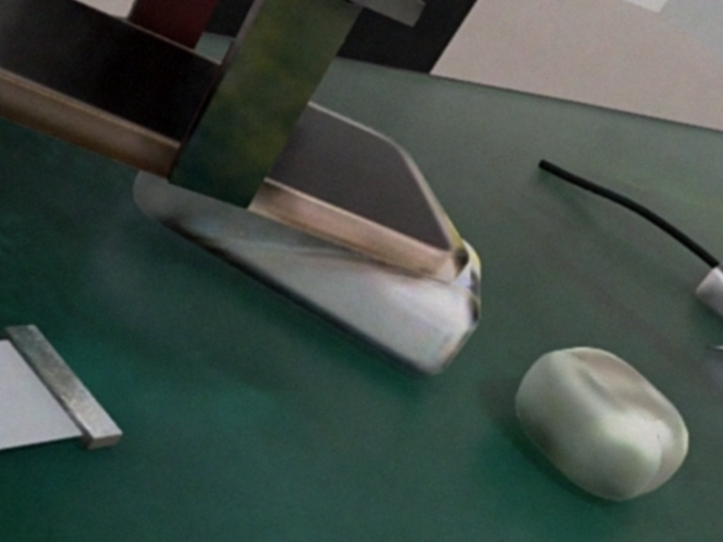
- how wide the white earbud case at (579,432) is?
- 55 mm.
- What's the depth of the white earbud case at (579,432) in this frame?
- 406 mm.
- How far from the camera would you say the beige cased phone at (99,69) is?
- 376 mm.
